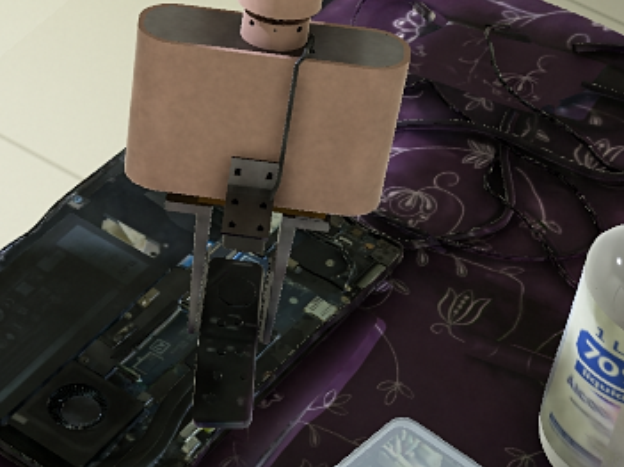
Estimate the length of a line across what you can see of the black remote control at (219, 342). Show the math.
Physical span ~ 3.5 cm
Opposite edges: (197, 341), (255, 346)
Span in the image = sqrt((255 - 197)**2 + (346 - 341)**2) = 58 px
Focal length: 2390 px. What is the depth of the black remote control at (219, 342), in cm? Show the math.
Depth = focal length * physical span / span in the image = 2390 * 3.5 / 58 = 144.2 cm
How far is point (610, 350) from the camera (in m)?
1.44
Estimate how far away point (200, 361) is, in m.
1.42
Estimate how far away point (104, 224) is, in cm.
167.3
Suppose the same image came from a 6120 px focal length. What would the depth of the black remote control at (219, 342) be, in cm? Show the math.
Depth = focal length * physical span / span in the image = 6120 * 3.5 / 58 = 369.3 cm
